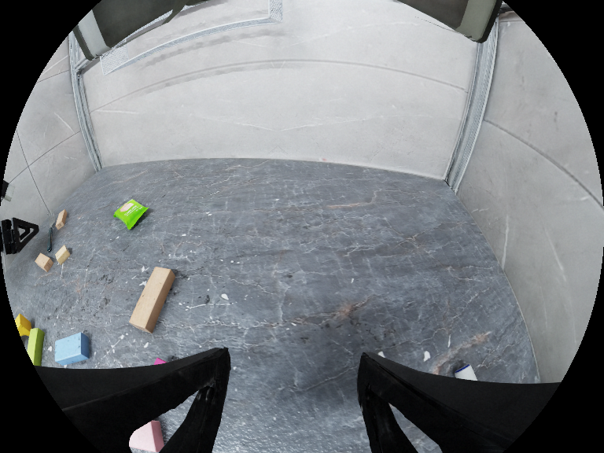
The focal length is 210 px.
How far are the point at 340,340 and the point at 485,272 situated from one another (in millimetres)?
239

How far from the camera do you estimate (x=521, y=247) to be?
0.218 meters

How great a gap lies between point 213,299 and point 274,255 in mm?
86

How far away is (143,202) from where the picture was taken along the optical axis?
1.056 ft

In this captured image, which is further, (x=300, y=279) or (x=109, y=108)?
(x=109, y=108)

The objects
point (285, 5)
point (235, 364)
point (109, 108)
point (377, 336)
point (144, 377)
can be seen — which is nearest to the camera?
point (144, 377)

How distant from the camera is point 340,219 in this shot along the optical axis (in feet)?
0.969

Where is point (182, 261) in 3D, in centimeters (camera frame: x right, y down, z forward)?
(-14.8, 4.3, 22.6)

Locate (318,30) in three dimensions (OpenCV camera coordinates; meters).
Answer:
(0.032, -0.393, 0.285)

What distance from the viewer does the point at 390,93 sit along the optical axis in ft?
1.159

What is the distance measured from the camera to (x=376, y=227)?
0.928 feet

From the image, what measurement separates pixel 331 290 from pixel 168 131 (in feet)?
1.898

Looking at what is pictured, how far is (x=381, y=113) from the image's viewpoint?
0.387 m

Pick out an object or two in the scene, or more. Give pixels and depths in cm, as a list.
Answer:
- natural wood block (153, 294): 17.2 cm

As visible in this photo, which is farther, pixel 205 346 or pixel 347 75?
pixel 347 75

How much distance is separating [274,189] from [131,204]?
27.4 centimetres

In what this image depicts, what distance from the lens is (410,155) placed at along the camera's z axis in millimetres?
430

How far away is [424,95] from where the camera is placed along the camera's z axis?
337 mm
